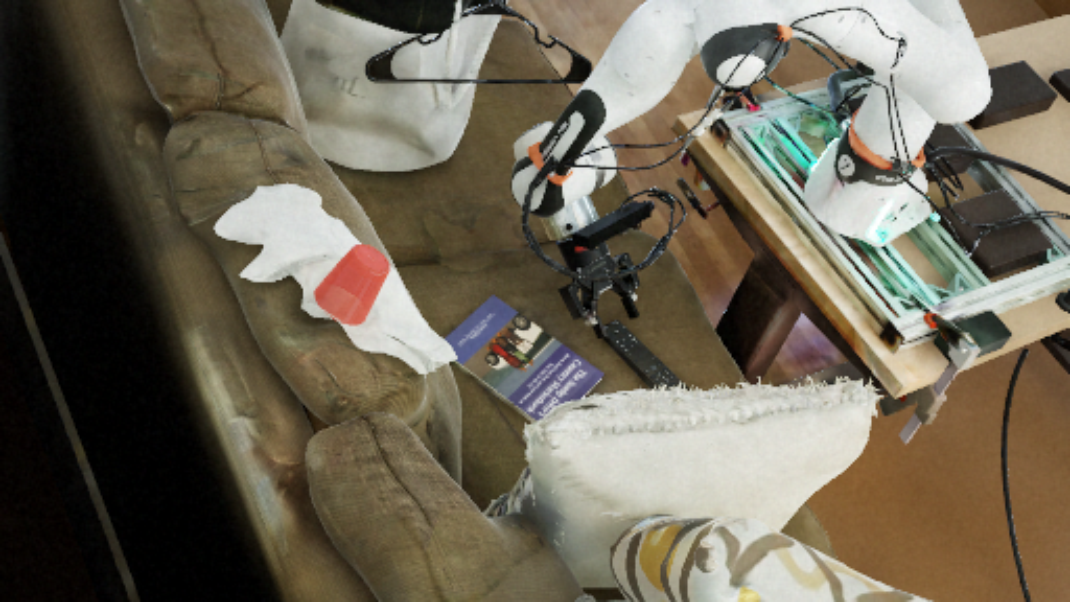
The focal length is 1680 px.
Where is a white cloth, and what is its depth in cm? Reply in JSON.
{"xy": [281, 230], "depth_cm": 214.0}
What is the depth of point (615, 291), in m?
2.76
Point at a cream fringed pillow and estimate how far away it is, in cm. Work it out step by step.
Position in the image: (734, 452)
Edges: (526, 517), (875, 395)
Span in pixels = √((875 - 526)² + (517 - 395)²) = 370 px
Actual span ≈ 49.1 cm
Distance from the camera = focal length × actual span / span in pixels = 1680 × 49.1 / 370 = 222.9 cm
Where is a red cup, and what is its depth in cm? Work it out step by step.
Position in the image: (343, 304)
Edges: (332, 319), (369, 245)
Span in pixels = √((369 - 332)² + (319 - 245)²) = 83 px
Actual span ≈ 10.4 cm
Distance from the camera = focal length × actual span / span in pixels = 1680 × 10.4 / 83 = 210.5 cm
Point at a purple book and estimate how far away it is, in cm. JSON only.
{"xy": [529, 364], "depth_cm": 268.1}
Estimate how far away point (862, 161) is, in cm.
255.8
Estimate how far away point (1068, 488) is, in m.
3.51
